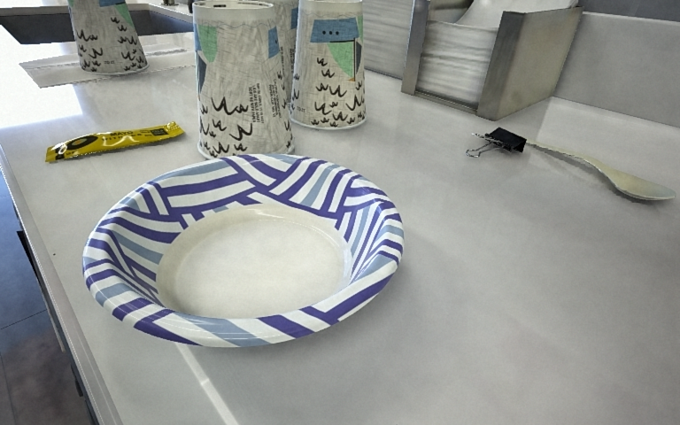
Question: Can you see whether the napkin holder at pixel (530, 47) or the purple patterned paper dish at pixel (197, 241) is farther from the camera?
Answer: napkin holder

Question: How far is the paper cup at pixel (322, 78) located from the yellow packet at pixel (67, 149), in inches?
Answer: 9.0

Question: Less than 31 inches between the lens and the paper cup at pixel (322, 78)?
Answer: yes

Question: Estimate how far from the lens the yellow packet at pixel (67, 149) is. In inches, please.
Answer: 12.3

